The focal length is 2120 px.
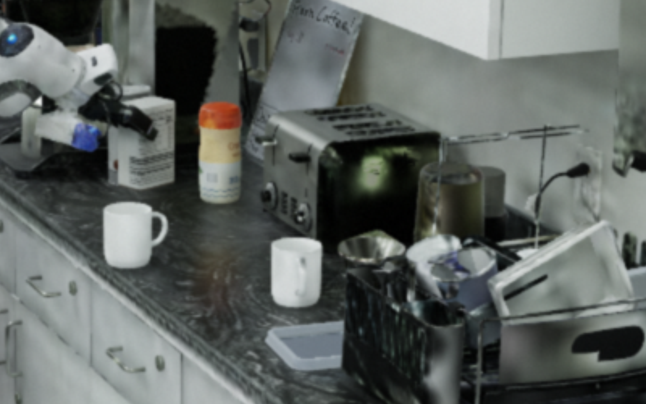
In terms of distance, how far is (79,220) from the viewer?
12.086 feet

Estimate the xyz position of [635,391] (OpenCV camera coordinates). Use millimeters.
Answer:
(418, 254, 2831)

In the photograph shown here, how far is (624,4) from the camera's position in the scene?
2778mm

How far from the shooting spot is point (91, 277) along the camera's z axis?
11.510ft

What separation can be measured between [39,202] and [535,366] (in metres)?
1.305

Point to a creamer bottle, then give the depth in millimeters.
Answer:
[228,159], 3777 millimeters

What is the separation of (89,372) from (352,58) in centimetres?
79.1

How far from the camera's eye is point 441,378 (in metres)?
2.723

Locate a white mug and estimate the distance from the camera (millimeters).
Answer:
(123,220), 3397 millimeters

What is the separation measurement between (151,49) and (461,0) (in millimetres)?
1194

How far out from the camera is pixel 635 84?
2771 mm

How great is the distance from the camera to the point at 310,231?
11.648 ft

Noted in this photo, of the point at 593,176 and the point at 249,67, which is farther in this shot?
the point at 249,67

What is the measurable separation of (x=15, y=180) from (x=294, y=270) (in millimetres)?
884

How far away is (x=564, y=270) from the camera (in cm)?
281.7

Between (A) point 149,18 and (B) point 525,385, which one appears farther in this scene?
(A) point 149,18

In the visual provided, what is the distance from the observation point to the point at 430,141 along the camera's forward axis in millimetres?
3556

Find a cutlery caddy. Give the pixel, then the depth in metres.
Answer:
(409, 353), 2.765 metres

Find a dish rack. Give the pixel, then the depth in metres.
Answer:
[598,366], 2.812 metres

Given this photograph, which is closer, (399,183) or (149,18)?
(399,183)

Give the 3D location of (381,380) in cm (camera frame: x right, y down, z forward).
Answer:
(7.9, 24.0, 285.5)
